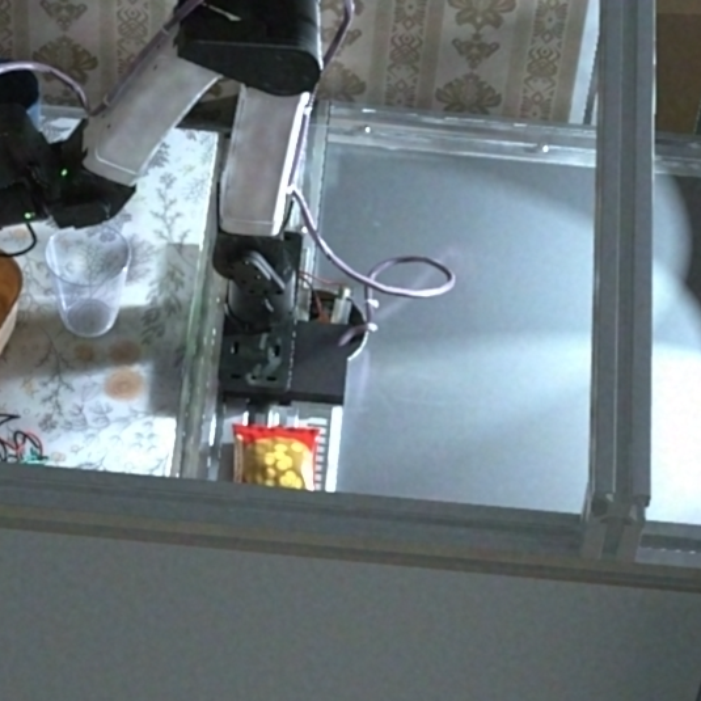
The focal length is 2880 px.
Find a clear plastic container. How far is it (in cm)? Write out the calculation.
Position in the image: (74, 274)
Edge pixels: (53, 289), (127, 269)
Size in pixels = √((127 - 53)² + (289 - 269)²) = 77 px
Actual size ≈ 7.5 cm
Distance from the camera = focal length × actual size / size in pixels = 2880 × 7.5 / 77 = 280.5 cm
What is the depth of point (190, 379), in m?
2.809
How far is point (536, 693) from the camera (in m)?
1.611
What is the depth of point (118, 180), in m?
2.610
